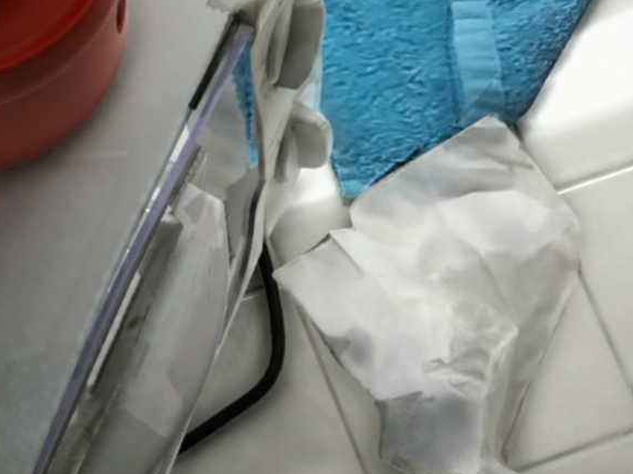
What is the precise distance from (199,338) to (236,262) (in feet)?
0.56

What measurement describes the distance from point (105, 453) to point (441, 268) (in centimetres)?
26.7

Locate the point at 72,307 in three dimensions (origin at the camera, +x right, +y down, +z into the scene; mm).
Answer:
(-84, 24, 1367)

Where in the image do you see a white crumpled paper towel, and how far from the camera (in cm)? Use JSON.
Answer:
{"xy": [397, 277], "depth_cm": 157.2}

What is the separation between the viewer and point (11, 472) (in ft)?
4.40

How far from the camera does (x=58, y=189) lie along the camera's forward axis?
138.9cm

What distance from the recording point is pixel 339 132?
1.62 metres

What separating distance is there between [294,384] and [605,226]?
0.469 feet

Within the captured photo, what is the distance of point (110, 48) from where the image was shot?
139.1 centimetres

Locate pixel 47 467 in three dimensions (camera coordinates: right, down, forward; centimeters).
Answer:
(-9.1, 7.8, 135.0)

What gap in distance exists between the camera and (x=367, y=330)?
154.9cm

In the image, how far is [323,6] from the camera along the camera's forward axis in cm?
148.6

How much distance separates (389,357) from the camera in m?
1.54

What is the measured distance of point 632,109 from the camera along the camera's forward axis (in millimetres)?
1628

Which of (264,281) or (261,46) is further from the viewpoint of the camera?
(264,281)

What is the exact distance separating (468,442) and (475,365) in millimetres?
30

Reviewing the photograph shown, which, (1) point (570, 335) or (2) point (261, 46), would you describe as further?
(1) point (570, 335)

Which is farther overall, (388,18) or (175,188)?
(388,18)
